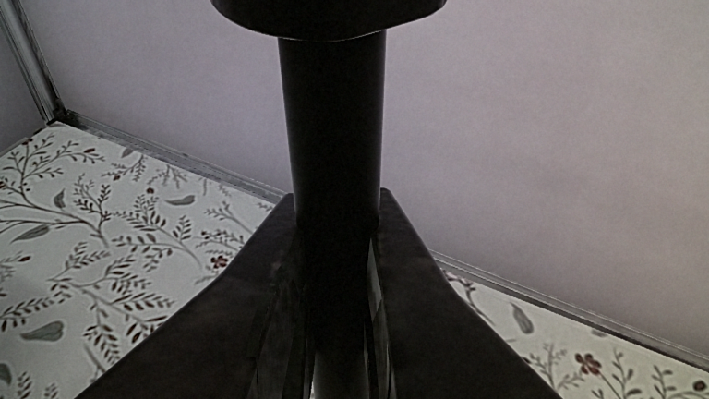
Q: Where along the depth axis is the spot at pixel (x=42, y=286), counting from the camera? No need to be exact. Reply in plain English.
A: Measured from the camera, the spot at pixel (x=42, y=286) is 46 cm away.
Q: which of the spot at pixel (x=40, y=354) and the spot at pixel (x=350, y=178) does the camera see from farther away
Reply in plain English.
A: Out of the spot at pixel (x=40, y=354) and the spot at pixel (x=350, y=178), the one further from the camera is the spot at pixel (x=40, y=354).
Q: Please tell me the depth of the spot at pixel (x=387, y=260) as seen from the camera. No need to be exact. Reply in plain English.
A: Relative to the camera, the spot at pixel (x=387, y=260) sits at a depth of 7 cm.
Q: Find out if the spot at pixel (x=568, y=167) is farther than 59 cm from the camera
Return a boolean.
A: False
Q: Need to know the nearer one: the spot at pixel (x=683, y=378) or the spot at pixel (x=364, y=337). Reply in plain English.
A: The nearer to the camera, of the spot at pixel (x=683, y=378) and the spot at pixel (x=364, y=337), is the spot at pixel (x=364, y=337).
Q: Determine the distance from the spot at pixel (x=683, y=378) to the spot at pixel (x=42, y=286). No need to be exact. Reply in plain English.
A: The spot at pixel (x=683, y=378) and the spot at pixel (x=42, y=286) sit about 52 cm from each other.
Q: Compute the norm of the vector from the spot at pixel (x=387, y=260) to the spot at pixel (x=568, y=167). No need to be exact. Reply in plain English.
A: The segment joining the spot at pixel (x=387, y=260) and the spot at pixel (x=568, y=167) has a length of 35 cm.
